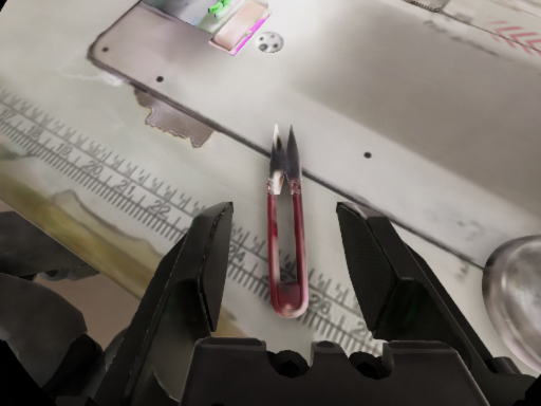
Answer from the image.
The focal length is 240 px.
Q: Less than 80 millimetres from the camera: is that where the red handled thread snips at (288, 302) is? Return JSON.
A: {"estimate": false}
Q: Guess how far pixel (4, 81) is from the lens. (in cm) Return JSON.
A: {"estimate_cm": 16.6}
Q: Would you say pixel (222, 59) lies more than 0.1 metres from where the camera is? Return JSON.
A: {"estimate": true}
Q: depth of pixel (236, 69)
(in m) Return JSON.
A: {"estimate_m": 0.170}
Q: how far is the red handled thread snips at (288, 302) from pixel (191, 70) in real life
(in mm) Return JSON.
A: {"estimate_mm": 165}
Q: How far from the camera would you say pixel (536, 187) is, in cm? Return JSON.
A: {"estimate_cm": 14.2}
